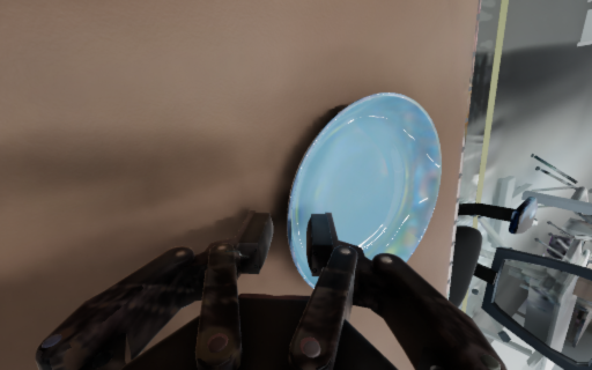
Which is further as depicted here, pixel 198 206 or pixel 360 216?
pixel 360 216

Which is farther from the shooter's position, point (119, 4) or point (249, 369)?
point (119, 4)

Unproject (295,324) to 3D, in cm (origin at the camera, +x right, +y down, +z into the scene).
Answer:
(0.0, 4.6, 7.9)

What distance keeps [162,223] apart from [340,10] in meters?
0.207

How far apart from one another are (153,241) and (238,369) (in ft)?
0.407

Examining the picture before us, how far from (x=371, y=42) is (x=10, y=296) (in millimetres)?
301

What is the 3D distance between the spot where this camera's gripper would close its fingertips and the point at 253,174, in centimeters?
4.8

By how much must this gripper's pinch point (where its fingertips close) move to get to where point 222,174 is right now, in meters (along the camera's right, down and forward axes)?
(-0.049, -0.037, -0.006)

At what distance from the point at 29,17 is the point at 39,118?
4.5cm

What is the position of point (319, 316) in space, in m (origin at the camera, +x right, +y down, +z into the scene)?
(0.007, 0.041, 0.075)

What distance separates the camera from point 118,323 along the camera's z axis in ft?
0.271

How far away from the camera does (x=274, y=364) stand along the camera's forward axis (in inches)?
2.61

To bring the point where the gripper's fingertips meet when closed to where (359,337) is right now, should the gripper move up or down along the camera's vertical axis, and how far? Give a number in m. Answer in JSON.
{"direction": "down", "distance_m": 0.019}

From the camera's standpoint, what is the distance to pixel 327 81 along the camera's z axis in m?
0.198

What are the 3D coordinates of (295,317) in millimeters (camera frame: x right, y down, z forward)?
(0, 45, 82)

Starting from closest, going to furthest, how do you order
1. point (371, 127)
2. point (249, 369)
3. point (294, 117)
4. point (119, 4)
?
point (249, 369), point (119, 4), point (294, 117), point (371, 127)

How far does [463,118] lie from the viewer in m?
0.317

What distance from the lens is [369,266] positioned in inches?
4.40

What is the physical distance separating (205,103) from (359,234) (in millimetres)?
192

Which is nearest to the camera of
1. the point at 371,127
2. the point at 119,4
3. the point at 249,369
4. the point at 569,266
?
the point at 249,369

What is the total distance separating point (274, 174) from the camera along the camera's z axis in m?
0.194

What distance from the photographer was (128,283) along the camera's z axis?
93mm

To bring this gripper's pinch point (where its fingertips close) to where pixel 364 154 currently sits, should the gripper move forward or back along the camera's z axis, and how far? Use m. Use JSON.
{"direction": "forward", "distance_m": 0.053}

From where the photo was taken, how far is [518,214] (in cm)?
89.0

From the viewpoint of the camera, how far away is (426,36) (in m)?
0.245

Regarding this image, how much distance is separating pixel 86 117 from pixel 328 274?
0.486 ft

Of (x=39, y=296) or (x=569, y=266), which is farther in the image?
(x=569, y=266)
